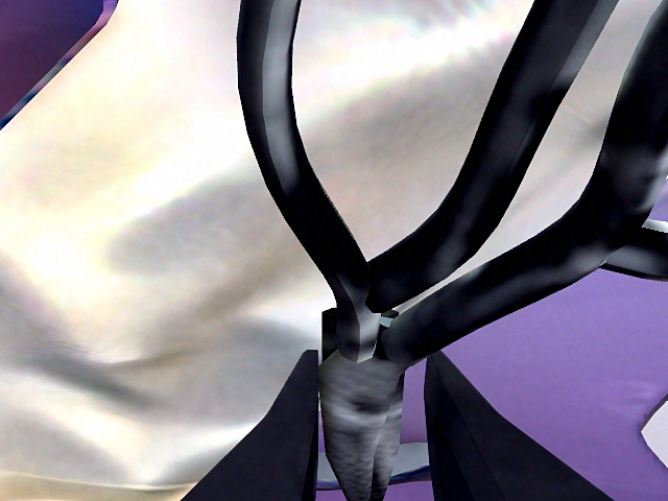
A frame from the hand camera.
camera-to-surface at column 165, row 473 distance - 31.9 cm
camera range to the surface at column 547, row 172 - 18.6 cm
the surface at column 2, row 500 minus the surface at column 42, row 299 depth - 12.4 cm
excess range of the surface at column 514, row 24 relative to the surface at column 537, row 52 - 6.0 cm
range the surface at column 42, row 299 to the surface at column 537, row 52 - 16.2 cm
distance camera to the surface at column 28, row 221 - 17.1 cm
